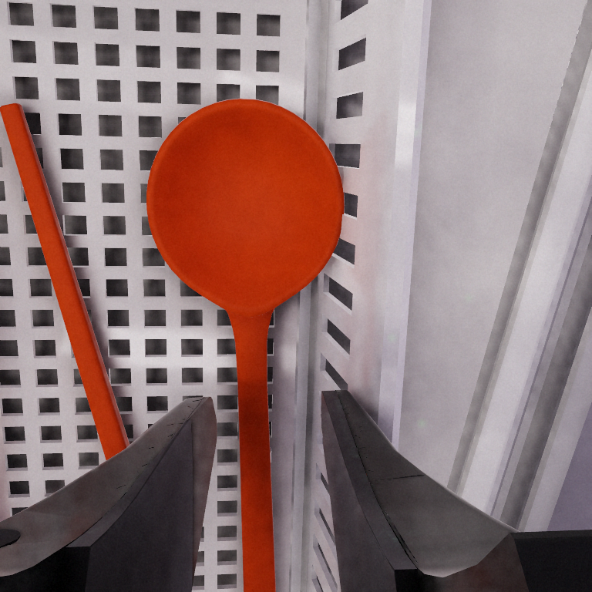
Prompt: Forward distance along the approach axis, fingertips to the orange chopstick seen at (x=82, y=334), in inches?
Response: Approx. 0.5 in.

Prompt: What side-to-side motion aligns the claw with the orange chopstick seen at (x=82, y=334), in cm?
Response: For the orange chopstick seen at (x=82, y=334): 4.1 cm to the left.

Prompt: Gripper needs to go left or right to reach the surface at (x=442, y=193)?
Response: Right.

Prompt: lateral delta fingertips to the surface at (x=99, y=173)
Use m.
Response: Maybe 0.035 m to the left.

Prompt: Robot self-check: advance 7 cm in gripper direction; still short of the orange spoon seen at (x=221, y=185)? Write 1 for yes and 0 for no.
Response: 0

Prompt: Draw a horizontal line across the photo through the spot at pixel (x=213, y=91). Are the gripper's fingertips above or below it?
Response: In the photo, the gripper's fingertips are below the spot at pixel (x=213, y=91).

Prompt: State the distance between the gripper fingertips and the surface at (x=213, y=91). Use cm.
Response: I estimate 6.2 cm.

